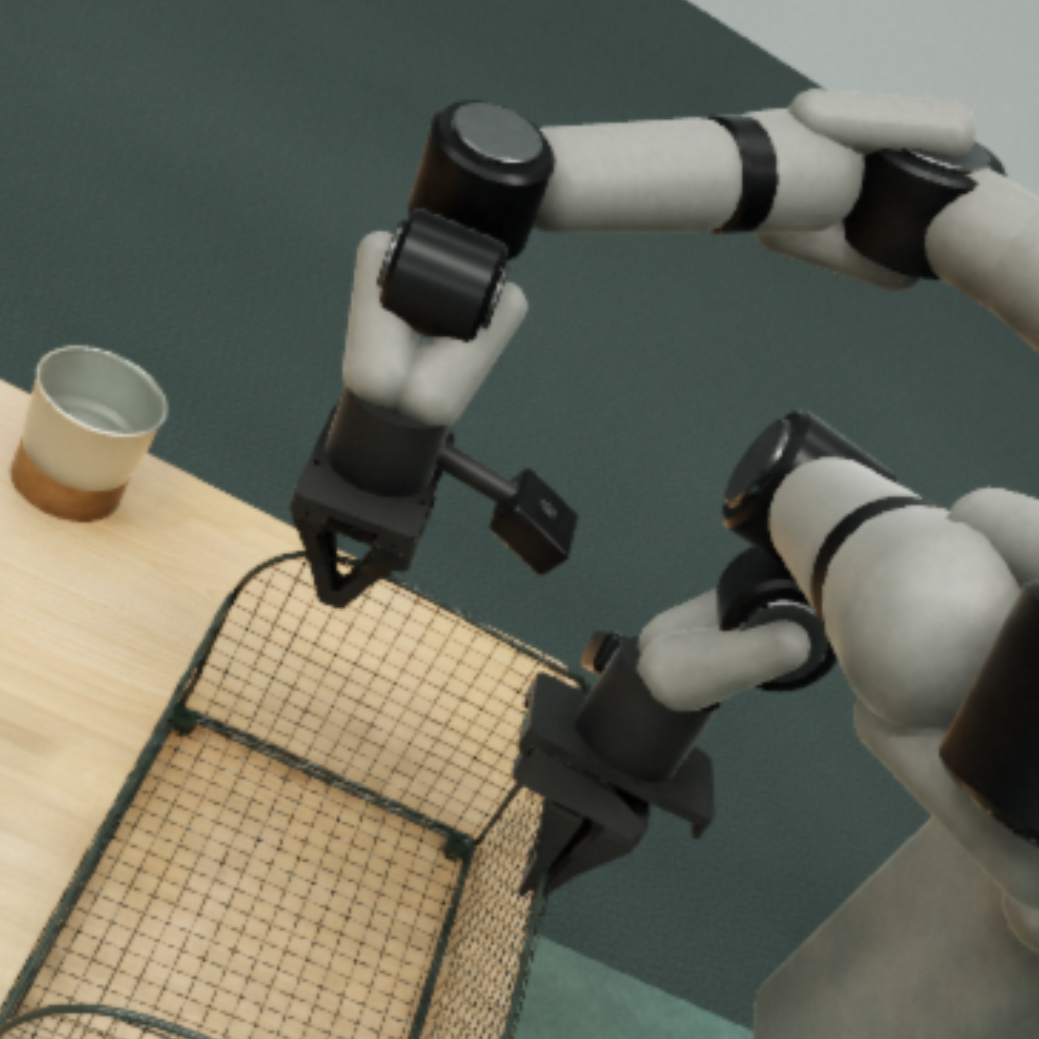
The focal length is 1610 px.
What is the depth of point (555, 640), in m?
2.158
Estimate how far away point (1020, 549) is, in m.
0.501
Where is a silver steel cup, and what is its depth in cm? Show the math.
Position in the image: (109, 415)
Opposite edges: (67, 518), (111, 354)
Span in pixels = sqrt((111 - 67)**2 + (518 - 354)**2) = 170 px
Real span ~ 10.8 cm
Distance from the camera = focal length * real span / span in pixels = 1610 * 10.8 / 170 = 102.3 cm
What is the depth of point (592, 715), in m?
0.774
